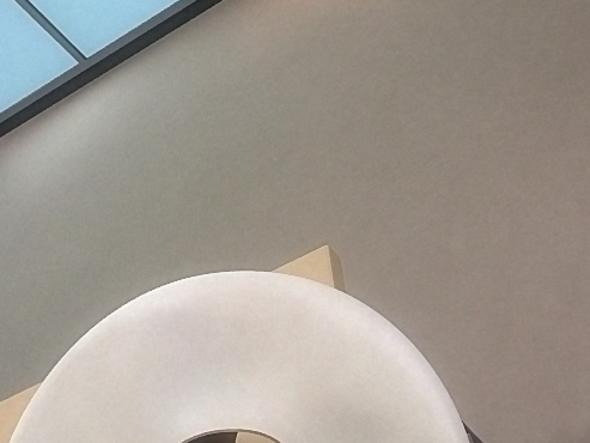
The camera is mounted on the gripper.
depth reading for the spot at pixel column 293, row 189 = 1.86 m.
the spot at pixel column 461, row 271 observed depth = 1.30 m.
the spot at pixel column 445, row 226 distance from lens = 1.40 m.
